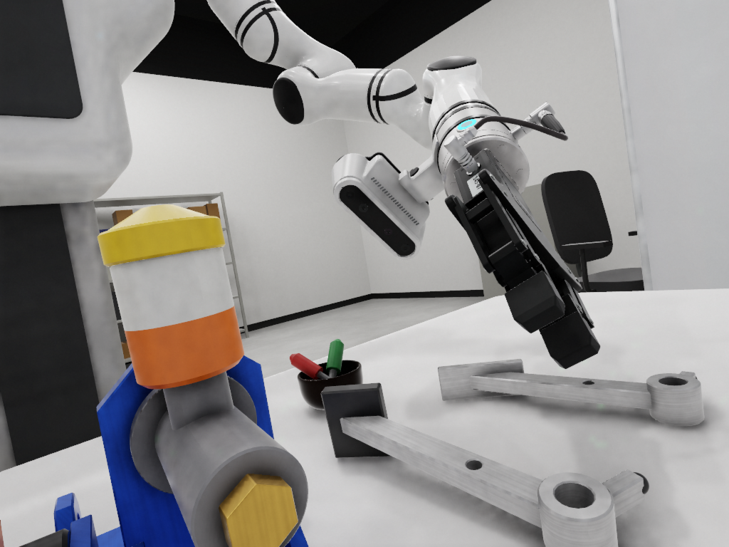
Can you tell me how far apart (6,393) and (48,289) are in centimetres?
12.4

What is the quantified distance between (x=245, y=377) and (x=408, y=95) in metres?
0.402

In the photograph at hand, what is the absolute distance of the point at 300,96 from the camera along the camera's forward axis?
521 mm

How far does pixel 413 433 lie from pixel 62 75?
0.435 m

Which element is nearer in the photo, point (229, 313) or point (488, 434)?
point (229, 313)

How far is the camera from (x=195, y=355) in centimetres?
10.3

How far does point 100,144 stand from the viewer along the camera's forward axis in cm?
41.5

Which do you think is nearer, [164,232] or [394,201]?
[164,232]

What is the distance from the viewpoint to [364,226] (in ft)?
1.137

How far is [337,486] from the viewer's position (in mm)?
222

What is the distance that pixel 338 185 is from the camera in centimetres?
32.7

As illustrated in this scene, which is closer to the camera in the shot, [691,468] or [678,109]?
[691,468]

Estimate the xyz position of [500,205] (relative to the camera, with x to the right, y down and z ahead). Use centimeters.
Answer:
(6.0, -3.0, 19.0)

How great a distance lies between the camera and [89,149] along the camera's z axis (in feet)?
1.347

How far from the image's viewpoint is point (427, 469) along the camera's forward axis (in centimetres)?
19.7

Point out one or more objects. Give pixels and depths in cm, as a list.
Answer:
- yellow white orange cylinder (184, 309): 10.2 cm
- brake pedal (352, 412): 24.1 cm
- red handled rod (310, 370): 33.8 cm
- throttle pedal (657, 397): 23.0 cm
- green handled rod (338, 347): 35.9 cm

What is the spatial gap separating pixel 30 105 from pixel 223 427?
42.2 cm

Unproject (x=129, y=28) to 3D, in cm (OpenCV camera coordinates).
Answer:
(-24.9, -26.0, 46.1)
